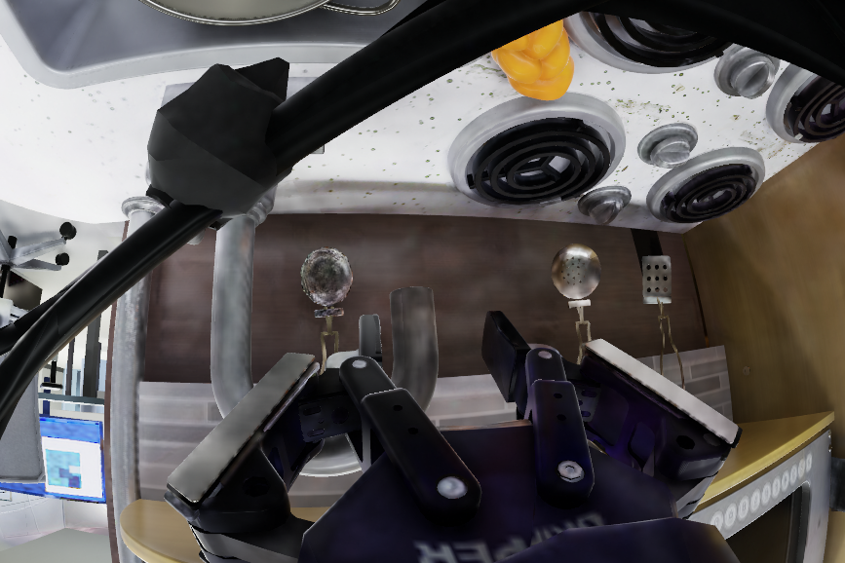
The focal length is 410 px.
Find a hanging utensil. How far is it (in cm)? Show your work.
Location: (323, 267)
Edges: (326, 246), (326, 305)
Apparent span = 305 - 246 = 59 px
Physical span: about 4.0 cm
Depth = focal length * physical span / apparent span = 410 * 4.0 / 59 = 27.8 cm
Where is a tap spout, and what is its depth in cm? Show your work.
Location: (230, 347)
Edges: (211, 316), (251, 317)
Apparent span = sqrt((251 - 211)^2 + (317 - 316)^2) = 40 px
Physical span: about 1.8 cm
Depth = focal length * physical span / apparent span = 410 * 1.8 / 40 = 18.4 cm
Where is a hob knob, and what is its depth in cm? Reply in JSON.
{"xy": [751, 75], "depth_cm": 14.2}
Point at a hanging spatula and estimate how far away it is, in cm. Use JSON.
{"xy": [653, 273], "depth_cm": 29.9}
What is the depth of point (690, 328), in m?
0.360
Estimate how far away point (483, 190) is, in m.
0.287
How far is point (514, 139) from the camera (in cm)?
22.9
